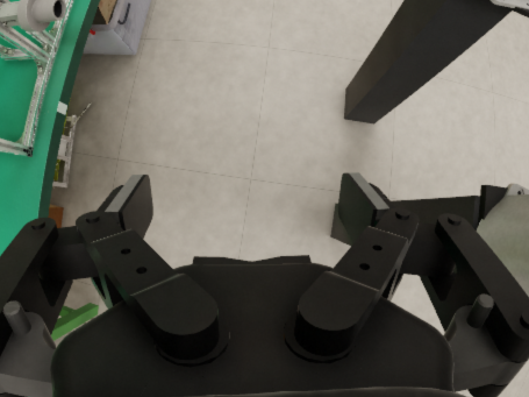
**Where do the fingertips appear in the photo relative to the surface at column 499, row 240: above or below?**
above

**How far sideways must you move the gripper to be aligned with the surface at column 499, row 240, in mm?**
right by 331 mm

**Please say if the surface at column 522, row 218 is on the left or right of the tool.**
right

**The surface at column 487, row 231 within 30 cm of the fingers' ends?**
no

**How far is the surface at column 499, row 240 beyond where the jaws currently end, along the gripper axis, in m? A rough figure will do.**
0.12 m

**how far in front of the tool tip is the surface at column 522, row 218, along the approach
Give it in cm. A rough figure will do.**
11 cm

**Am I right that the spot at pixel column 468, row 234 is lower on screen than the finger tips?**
yes

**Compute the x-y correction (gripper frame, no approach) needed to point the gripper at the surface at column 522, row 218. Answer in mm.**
right by 351 mm; down by 100 mm

